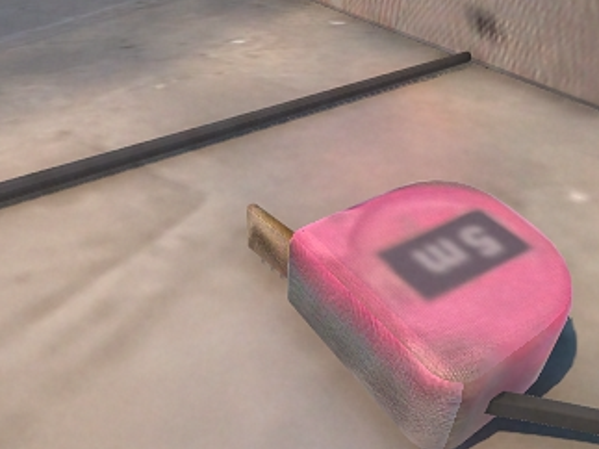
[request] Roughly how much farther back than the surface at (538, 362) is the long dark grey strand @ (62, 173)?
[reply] Depth difference is 7.9 cm.
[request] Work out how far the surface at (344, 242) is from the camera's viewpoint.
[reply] I'd say 14.6 cm.
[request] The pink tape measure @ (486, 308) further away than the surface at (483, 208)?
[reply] nope
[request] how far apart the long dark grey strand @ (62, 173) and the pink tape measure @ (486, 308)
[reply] Estimated: 16.2 cm.
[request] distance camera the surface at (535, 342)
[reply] Its depth is about 12.3 cm.
